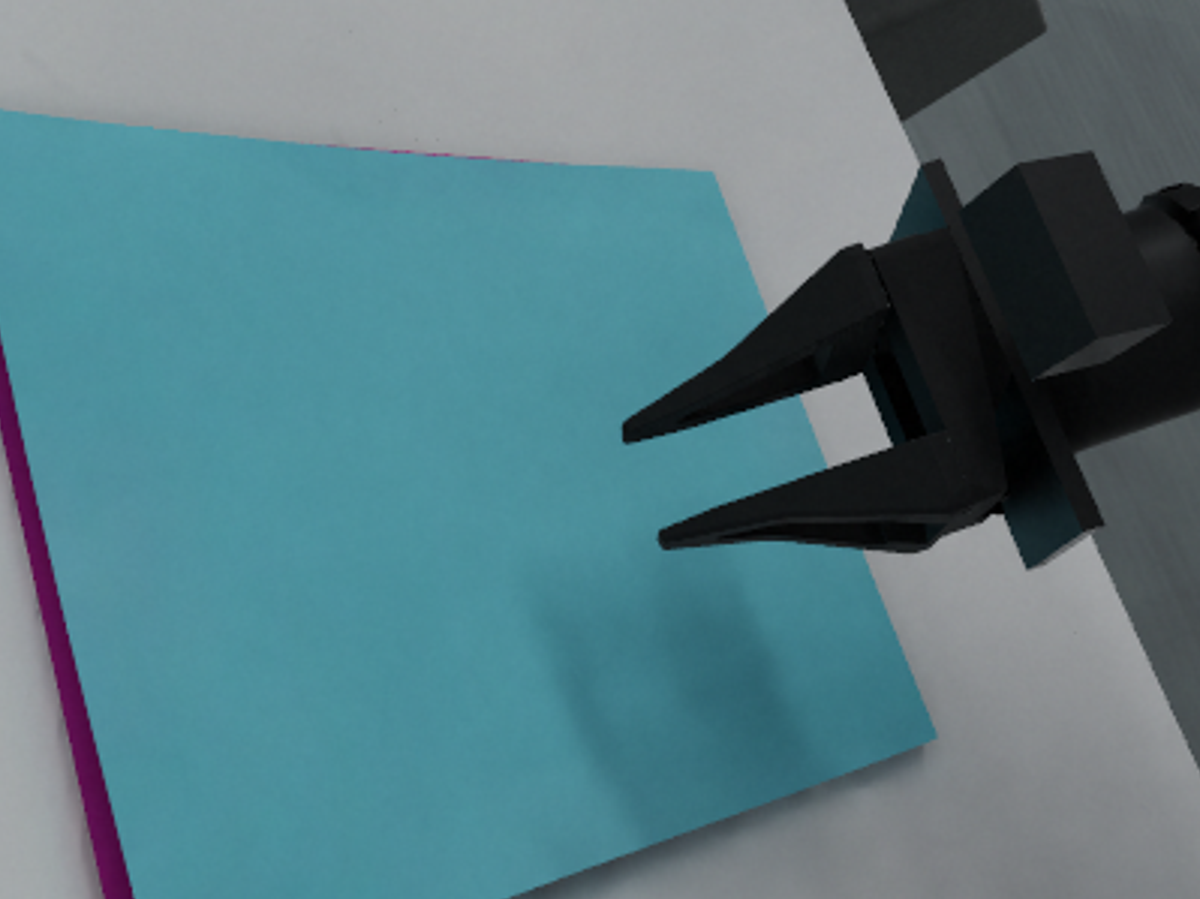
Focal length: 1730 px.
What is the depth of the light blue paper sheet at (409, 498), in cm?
46.7
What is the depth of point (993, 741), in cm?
60.5
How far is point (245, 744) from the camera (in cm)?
39.1
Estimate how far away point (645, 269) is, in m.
0.588
